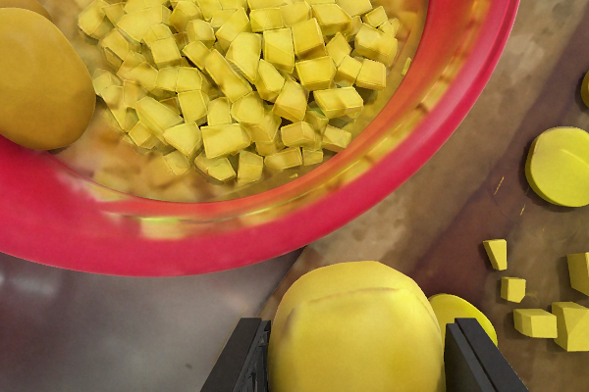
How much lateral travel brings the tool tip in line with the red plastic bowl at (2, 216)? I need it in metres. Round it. left by 0.17
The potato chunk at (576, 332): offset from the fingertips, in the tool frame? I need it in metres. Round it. right by 0.15, down by 0.06 and forward by 0.10
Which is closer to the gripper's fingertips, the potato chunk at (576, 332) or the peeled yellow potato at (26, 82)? potato chunk
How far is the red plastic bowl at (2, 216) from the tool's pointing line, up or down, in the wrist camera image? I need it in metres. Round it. up by 0.03
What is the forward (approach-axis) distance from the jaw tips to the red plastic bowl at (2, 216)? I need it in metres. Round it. 0.06
